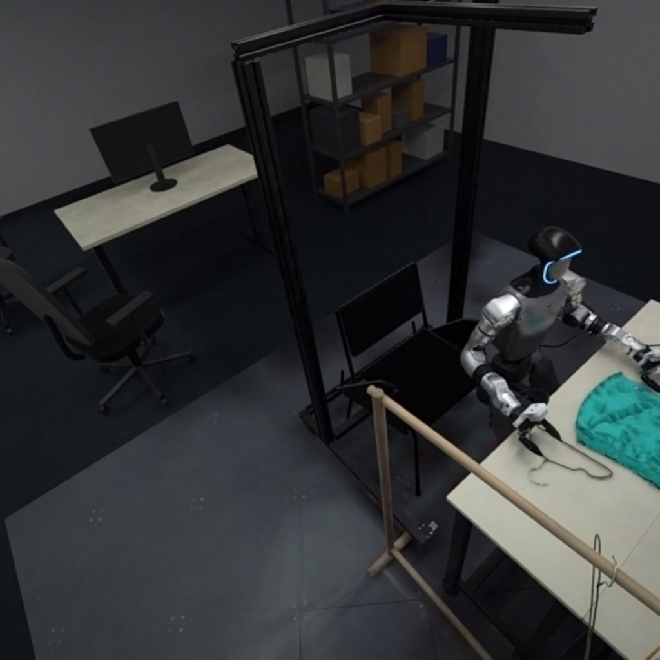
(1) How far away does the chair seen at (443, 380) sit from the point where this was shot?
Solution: 1.97 meters.
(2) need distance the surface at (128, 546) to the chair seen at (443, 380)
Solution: 1.64 meters.
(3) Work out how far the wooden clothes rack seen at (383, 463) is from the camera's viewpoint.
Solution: 1.35 meters.
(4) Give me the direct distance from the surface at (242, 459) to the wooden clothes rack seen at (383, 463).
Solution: 1.19 meters.
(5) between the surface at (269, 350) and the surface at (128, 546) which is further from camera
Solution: The surface at (269, 350).
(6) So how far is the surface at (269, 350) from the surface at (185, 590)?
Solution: 1.42 meters.
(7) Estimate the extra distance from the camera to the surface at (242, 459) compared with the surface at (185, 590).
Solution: 0.43 meters.
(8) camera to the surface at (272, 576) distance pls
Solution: 1.89 meters.
